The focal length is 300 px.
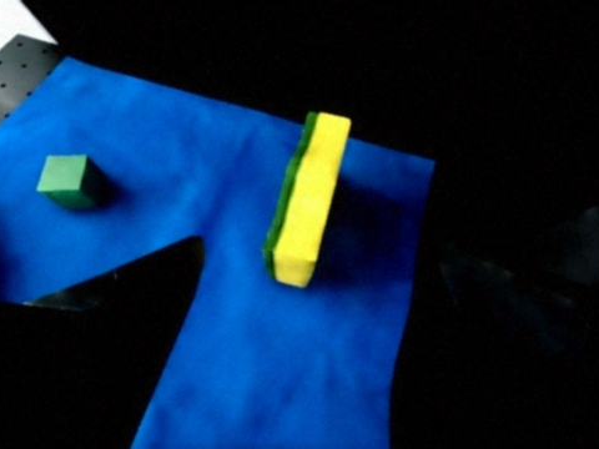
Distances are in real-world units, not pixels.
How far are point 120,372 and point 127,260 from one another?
182 millimetres

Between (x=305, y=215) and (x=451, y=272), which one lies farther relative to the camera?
(x=305, y=215)

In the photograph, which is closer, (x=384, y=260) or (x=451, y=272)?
(x=451, y=272)

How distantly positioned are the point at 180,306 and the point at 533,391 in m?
0.095

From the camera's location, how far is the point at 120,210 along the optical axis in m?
0.239

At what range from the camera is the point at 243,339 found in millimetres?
205

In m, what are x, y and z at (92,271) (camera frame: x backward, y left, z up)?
(-0.218, 0.152, -0.034)

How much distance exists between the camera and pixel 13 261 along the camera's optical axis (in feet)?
0.713

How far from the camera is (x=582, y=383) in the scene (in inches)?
2.47

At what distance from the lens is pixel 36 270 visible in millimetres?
216

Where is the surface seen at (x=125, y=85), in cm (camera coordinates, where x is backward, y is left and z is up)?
(-29.4, 17.2, 13.8)

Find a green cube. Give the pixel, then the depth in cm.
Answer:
(69, 171), 21.6 cm

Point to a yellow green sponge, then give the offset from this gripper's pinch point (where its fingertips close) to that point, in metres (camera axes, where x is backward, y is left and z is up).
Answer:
(298, 261), offset (-0.048, 0.009, -0.010)

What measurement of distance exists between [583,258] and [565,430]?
31.9 cm

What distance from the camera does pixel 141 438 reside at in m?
0.178

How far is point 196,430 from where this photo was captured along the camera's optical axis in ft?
0.597

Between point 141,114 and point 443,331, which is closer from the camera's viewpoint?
point 443,331

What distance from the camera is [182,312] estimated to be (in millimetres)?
91

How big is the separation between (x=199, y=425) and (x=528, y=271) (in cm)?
19.5
